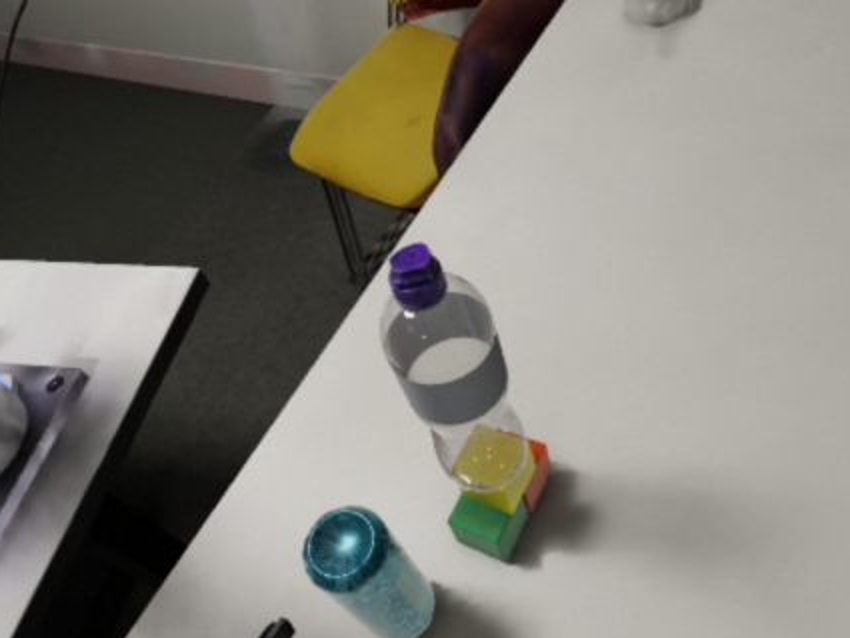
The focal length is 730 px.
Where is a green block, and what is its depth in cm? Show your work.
Pixel: (497, 529)
Endpoints: (456, 505), (518, 533)
Span in the image = √((518 - 456)² + (533 - 505)²) = 68 px
True span ≈ 6.3 cm
Distance from the camera = focal length · true span / span in the image = 730 · 6.3 / 68 = 67.6 cm
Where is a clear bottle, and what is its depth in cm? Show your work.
Pixel: (463, 383)
Endpoints: (410, 405), (505, 367)
Span in the image = √((505 - 410)² + (405 - 367)²) = 102 px
True span ≈ 6.8 cm
Distance from the camera = focal length · true span / span in the image = 730 · 6.8 / 102 = 48.7 cm
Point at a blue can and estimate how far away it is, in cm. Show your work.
Pixel: (343, 539)
Endpoints: (340, 605), (401, 544)
Span in the image = √((401 - 340)² + (605 - 544)²) = 86 px
True span ≈ 6.2 cm
Distance from the camera = focal length · true span / span in the image = 730 · 6.2 / 86 = 52.6 cm
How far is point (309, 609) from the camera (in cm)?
67.1
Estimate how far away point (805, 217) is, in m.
0.787
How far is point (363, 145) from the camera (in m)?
1.425
